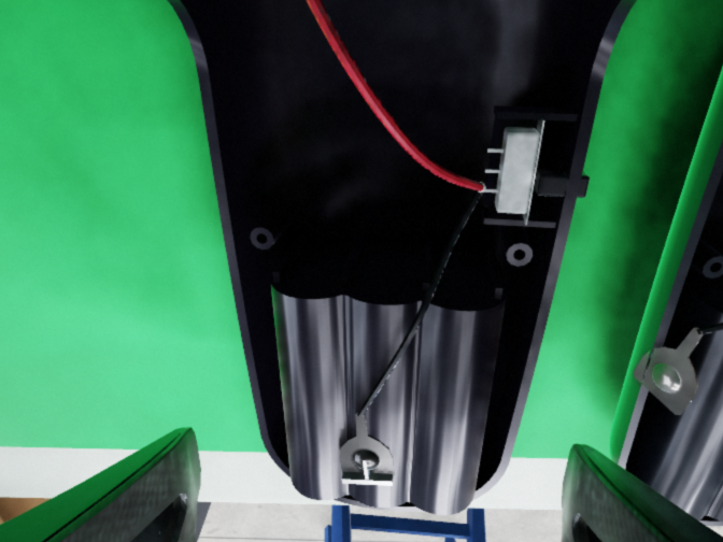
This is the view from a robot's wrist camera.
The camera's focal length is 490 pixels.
**Question:** Tell me the distance from the camera to pixel (439, 127). [centimeters] Return JSON.
**Answer:** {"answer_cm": 9.1}

**Question:** Work out which of pixel (440, 351) and pixel (161, 391) is closer to the camera. Return JSON.
**Answer:** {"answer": "pixel (440, 351)"}

**Question:** In the actual world, pixel (201, 331) is how far from pixel (449, 426) in centimeters? Return JSON.
**Answer:** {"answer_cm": 6.5}

**Question:** Which has the larger distance to the camera, pixel (171, 239) or pixel (150, 513)? Return JSON.
**Answer:** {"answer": "pixel (171, 239)"}

